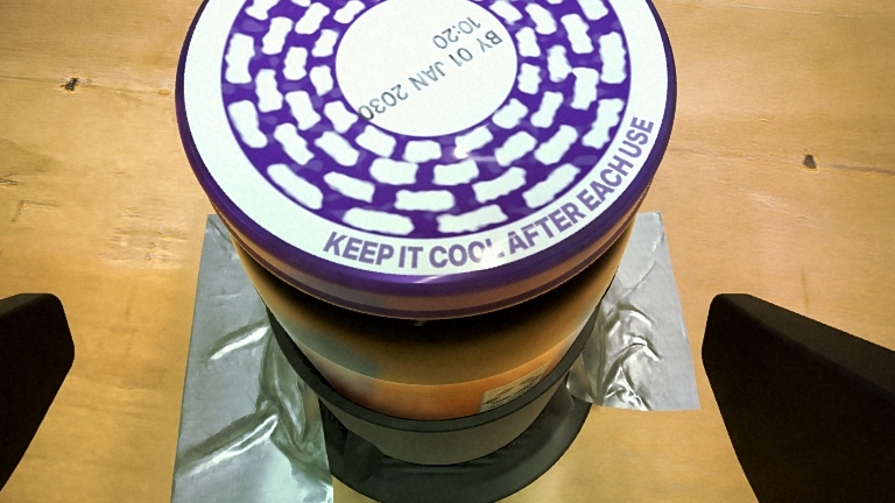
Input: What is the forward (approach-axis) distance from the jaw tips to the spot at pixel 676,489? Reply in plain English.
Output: Along where the gripper points, the separation between its tips and the spot at pixel 676,489 is 6.9 cm.
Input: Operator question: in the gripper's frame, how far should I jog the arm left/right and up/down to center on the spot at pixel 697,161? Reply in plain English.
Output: The in-plane displacement from the gripper axis to the spot at pixel 697,161 amounts to 10.3 cm to the right and 2.0 cm down.
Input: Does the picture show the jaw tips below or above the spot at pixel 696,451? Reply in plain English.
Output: In the picture, the jaw tips are above the spot at pixel 696,451.
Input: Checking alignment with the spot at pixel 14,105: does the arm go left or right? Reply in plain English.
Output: Relative to my fingers, the spot at pixel 14,105 is on my left.
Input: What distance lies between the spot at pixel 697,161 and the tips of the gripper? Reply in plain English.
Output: Measured from the fingertips, the spot at pixel 697,161 is 18.7 cm away.
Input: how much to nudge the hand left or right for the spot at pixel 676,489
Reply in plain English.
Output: The lateral move that lines the hand up with the spot at pixel 676,489 is 7.8 cm to the right.
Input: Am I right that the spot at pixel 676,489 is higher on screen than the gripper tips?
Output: No.
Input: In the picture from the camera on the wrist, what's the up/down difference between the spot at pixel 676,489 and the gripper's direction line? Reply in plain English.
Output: The up/down move of the end effector in its own frame that lines it up with the spot at pixel 676,489 is 9.8 cm down.
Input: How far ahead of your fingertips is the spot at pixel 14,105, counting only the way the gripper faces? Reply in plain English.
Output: Moving straight along its axis, the tool tip reaches the level of the spot at pixel 14,105 after 17.4 cm.
